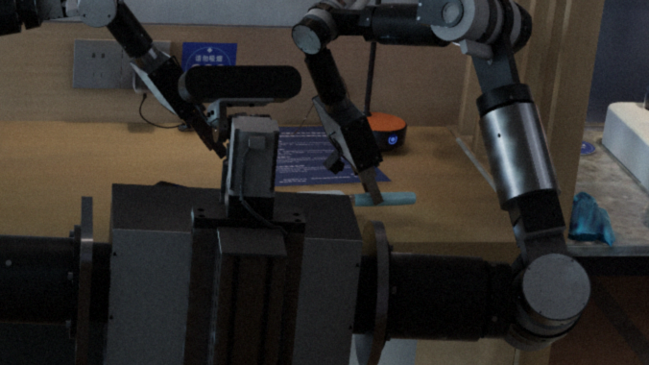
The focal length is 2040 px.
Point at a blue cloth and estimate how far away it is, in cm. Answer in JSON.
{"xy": [588, 223], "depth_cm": 325.4}
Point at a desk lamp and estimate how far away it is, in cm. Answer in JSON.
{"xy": [381, 128], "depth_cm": 355.3}
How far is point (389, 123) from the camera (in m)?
3.579
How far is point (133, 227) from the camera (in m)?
2.662
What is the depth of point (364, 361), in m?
2.797
